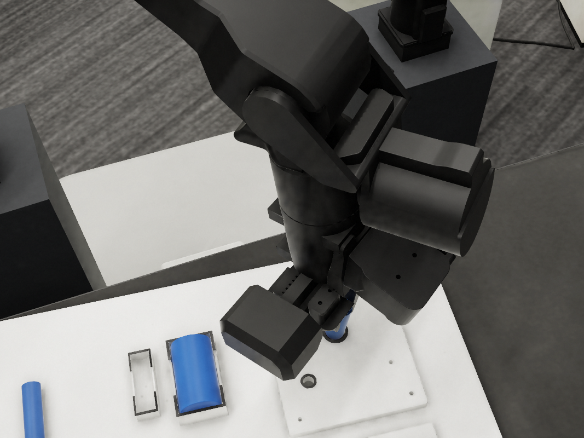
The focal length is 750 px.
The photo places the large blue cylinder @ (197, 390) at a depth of 56.9 cm.
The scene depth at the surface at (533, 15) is 198.1 cm.
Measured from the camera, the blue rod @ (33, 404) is 58.5 cm away.
